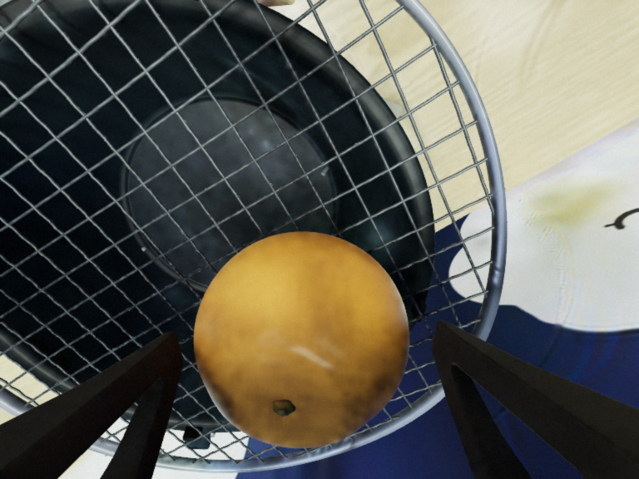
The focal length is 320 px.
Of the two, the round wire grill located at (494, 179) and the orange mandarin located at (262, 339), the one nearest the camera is the orange mandarin.
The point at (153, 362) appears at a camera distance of 9.2 cm.
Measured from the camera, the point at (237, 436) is 32.7 cm away.
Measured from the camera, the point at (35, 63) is 10.4 cm away.
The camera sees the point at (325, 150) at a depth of 21.5 cm.
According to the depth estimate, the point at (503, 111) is 28.3 cm from the camera.
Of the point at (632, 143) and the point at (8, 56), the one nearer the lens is the point at (8, 56).
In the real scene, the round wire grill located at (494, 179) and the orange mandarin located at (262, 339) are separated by 9.7 cm, point to point.
